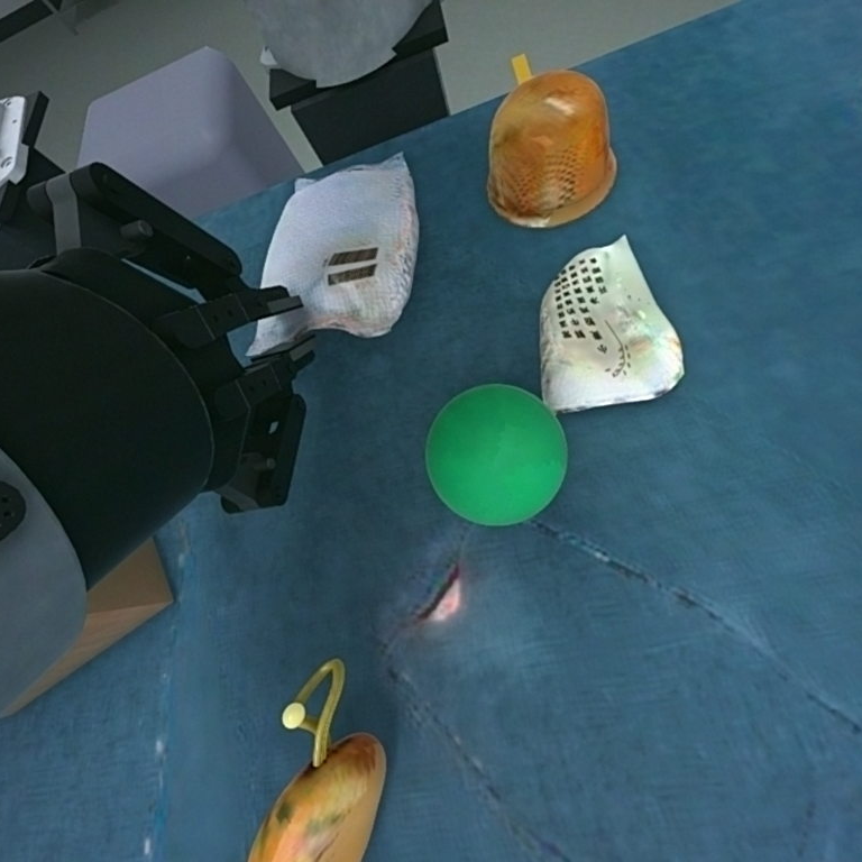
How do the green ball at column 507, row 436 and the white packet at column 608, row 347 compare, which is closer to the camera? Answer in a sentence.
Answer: Weighing the green ball at column 507, row 436 against the white packet at column 608, row 347 for camera distance, the nearer is the green ball.
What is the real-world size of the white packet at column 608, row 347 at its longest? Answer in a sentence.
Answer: The length of the white packet at column 608, row 347 is about 8.7 cm.
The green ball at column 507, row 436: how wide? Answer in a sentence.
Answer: A gripper closing on the green ball at column 507, row 436 needs an opening of about 6.0 cm.
